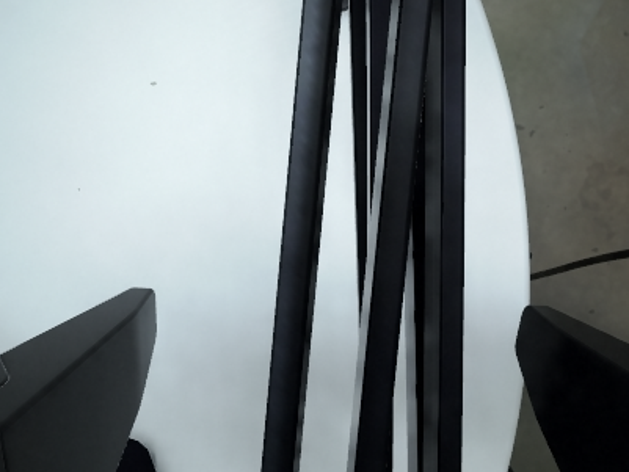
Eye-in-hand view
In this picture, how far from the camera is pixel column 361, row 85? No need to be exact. Pixel column 361, row 85 sits about 13 cm away.
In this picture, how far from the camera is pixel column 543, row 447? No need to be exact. Pixel column 543, row 447 sits about 102 cm away.
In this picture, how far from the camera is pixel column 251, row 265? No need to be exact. Pixel column 251, row 265 sits about 33 cm away.
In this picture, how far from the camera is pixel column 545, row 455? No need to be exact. Pixel column 545, row 455 sits about 102 cm away.
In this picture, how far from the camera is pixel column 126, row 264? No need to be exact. Pixel column 126, row 264 sits about 33 cm away.
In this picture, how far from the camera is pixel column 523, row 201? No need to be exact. Pixel column 523, row 201 sits about 32 cm away.
